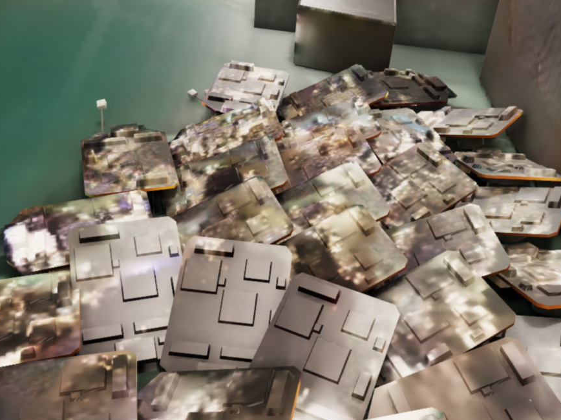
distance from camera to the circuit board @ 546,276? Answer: Approx. 246 millimeters.
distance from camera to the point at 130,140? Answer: Approx. 313 millimeters.
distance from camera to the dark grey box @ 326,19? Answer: Approx. 397 millimeters.
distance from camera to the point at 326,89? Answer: Approx. 367 millimeters.
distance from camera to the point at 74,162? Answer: Approx. 319 millimeters.
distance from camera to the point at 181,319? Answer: Approx. 224 millimeters.
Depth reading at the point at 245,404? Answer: Approx. 190 millimeters.
